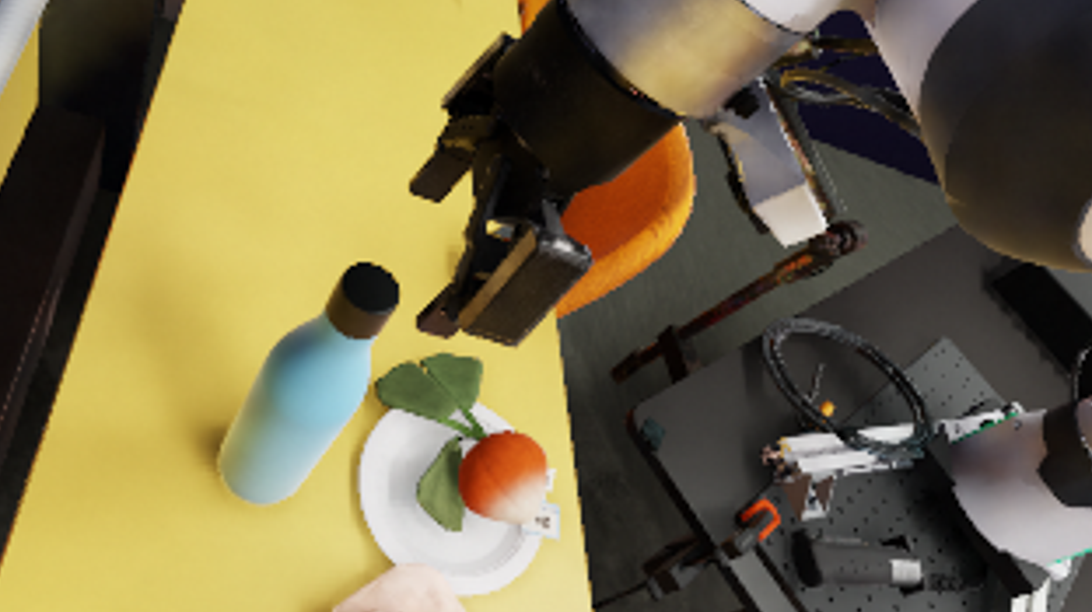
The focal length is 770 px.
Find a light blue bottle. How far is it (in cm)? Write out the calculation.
Position in the image: (299, 382)
Edge pixels: (250, 388), (339, 432)
Size in the image = sqrt((339 - 250)^2 + (432 - 388)^2) = 99 px
Actual size: about 6.5 cm
Distance = focal length * actual size / size in the image = 770 * 6.5 / 99 = 50.6 cm
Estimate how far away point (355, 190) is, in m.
0.84
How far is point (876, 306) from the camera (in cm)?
115.2
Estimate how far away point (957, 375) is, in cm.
110.9
